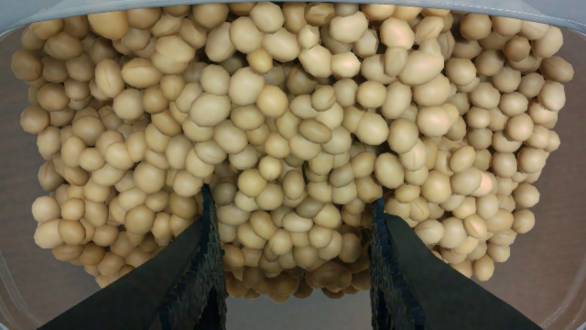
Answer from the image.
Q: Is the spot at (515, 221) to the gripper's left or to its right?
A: Right for the spot at (515, 221).
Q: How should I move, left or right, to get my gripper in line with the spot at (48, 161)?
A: The spot at (48, 161)? left.
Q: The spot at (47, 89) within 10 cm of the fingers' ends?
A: Yes.
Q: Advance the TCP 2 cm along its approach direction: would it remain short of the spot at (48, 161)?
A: No.
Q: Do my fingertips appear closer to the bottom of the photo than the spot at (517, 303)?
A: No.
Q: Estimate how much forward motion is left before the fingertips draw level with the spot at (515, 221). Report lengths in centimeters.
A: 0.7 cm from the fingertips.
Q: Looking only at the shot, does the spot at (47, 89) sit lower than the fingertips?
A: No.
